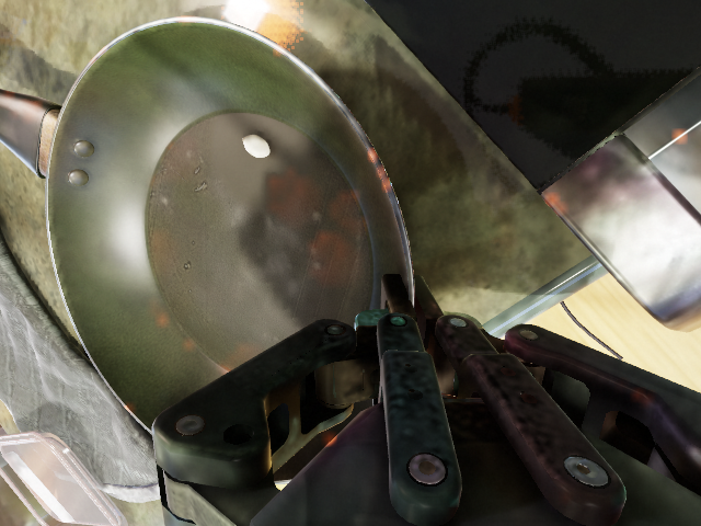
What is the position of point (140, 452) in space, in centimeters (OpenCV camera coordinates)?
(-15.9, 14.3, 32.3)

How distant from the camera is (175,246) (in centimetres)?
23.9

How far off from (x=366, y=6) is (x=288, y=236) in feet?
0.334

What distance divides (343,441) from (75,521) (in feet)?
1.609

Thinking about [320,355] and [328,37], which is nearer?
[320,355]

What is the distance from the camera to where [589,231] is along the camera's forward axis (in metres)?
0.160

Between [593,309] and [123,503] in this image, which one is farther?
[593,309]

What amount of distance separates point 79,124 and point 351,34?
0.135 m

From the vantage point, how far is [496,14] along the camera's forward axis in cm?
15.9

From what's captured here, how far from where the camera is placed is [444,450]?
75mm

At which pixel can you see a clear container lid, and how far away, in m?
(22, 460), 0.395 m

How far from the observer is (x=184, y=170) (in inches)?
8.77

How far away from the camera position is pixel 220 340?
0.242 metres

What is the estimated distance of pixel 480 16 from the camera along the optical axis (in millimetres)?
161

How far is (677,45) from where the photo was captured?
0.464 ft

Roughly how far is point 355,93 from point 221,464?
0.522 feet

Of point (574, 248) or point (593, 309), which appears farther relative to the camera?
point (593, 309)

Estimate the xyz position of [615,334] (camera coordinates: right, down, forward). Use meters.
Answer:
(0.603, 0.164, 1.032)
